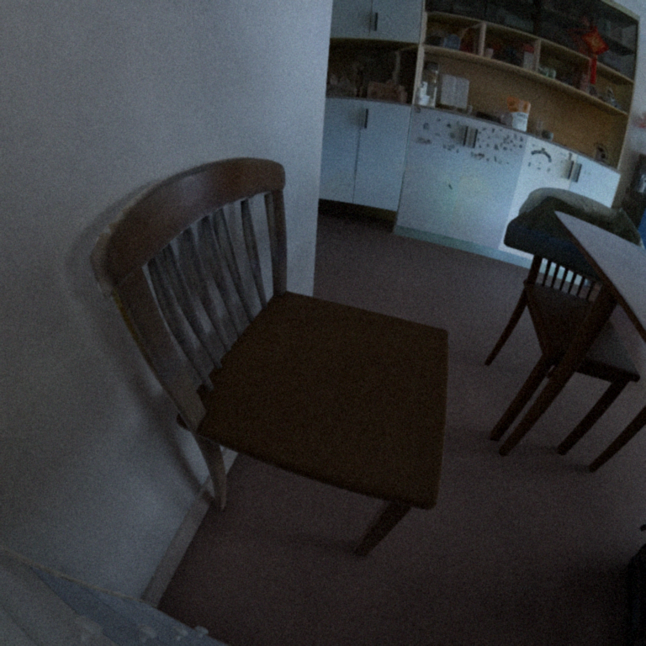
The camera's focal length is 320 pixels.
**By what amount is the point at x=545, y=234 deeper than the point at x=429, y=355?
A. 224mm B. 111mm C. 56mm**
A

**Estimate the distance between the camera and the chair at x=304, y=366.
A. 557mm B. 892mm**
A

**Tell which is farther away: the point at x=255, y=420 or the point at x=145, y=203.
A. the point at x=255, y=420 B. the point at x=145, y=203**
A

**Depth to the point at x=383, y=385, please.
A. 533mm B. 3402mm C. 1834mm D. 988mm**
A

